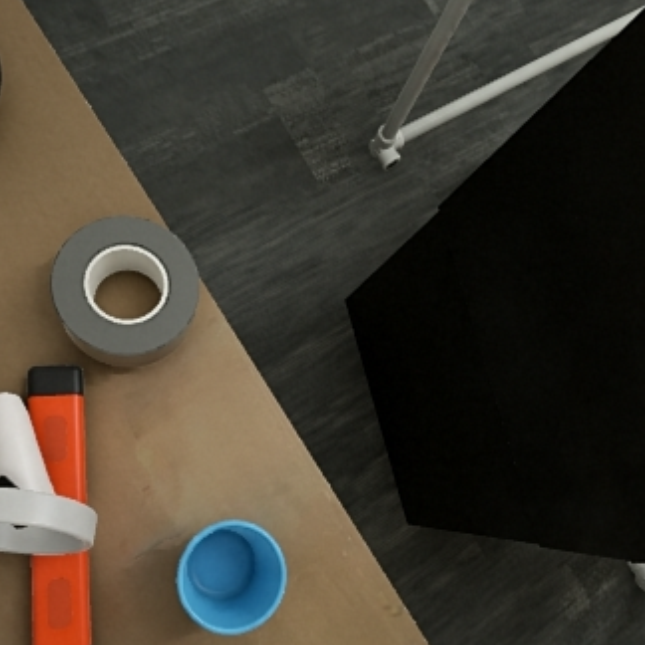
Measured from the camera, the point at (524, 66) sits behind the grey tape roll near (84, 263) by 1.14 m.
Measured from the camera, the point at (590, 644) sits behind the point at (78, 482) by 0.85 m.
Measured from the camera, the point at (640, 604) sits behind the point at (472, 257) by 0.50 m.
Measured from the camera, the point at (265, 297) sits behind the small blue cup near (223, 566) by 0.82 m.
